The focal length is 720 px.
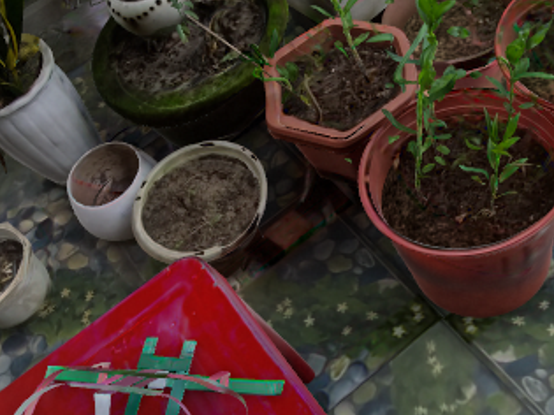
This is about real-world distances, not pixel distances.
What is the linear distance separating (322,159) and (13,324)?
0.716m

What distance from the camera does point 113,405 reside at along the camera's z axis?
0.813m

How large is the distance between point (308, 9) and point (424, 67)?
82.5cm

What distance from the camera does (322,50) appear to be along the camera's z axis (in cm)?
135.2

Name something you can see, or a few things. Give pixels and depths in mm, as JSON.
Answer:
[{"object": "moss covered dark pot", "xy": [120, 50], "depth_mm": 1537}, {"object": "white pot", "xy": [23, 95], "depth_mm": 1435}, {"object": "terracotta hexagonal pot", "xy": [315, 116], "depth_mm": 1251}, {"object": "terracotta round pot", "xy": [516, 259], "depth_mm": 1070}]

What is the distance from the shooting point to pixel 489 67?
1.348 meters

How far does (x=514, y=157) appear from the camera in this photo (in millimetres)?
1162

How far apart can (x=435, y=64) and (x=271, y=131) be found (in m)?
0.348

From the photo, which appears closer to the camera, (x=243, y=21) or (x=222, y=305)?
(x=222, y=305)

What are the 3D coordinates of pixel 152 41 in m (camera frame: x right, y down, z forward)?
(-0.257, -0.343, 1.509)

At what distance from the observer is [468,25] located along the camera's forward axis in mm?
1446

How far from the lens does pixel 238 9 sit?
1.493 m

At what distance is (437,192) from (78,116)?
0.812 metres

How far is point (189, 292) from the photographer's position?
863 millimetres

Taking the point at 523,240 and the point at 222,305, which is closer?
the point at 222,305

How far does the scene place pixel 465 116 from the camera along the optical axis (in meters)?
1.232

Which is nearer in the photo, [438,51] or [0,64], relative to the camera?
[0,64]

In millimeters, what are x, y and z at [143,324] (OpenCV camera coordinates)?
(-157, 138, 858)
